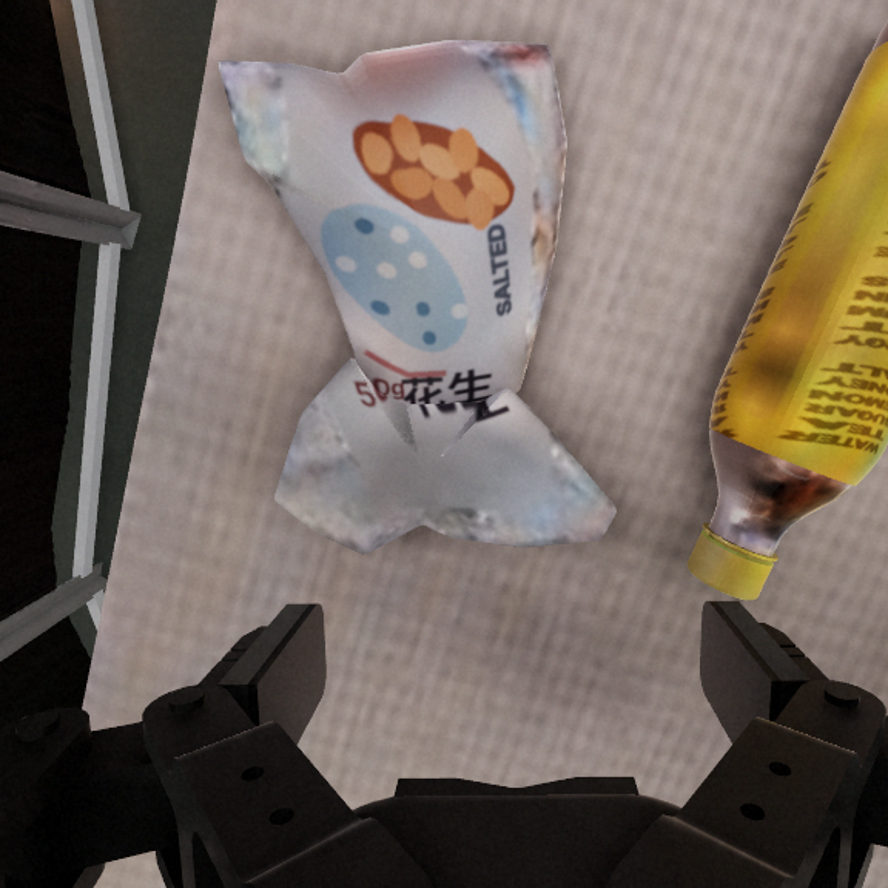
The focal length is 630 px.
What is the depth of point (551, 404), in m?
0.25
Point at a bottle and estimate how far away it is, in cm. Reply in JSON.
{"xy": [879, 228], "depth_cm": 19.1}
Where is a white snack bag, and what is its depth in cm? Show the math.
Position in the image: (406, 150)
Endpoints: (386, 49), (449, 536)
Span in pixels = sqrt((449 - 386)**2 + (536 - 49)**2) = 491 px
Physical span ~ 16.9 cm
Distance = focal length * physical span / span in pixels = 630 * 16.9 / 491 = 21.7 cm
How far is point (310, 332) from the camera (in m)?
0.24
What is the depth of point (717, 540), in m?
0.23
